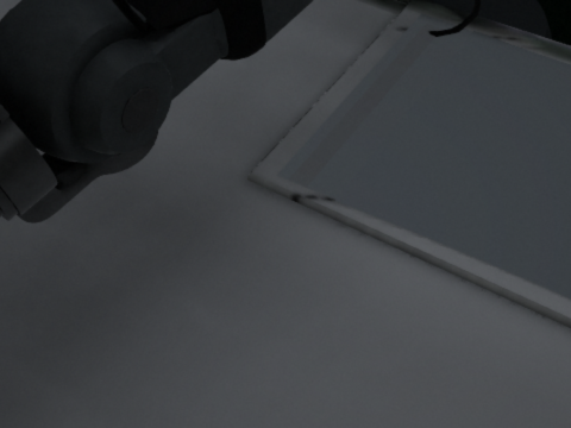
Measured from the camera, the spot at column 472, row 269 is 0.61 m away.
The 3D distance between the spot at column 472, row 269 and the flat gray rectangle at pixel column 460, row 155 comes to 0.11 m.
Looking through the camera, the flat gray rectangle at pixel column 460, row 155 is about 0.68 m away.
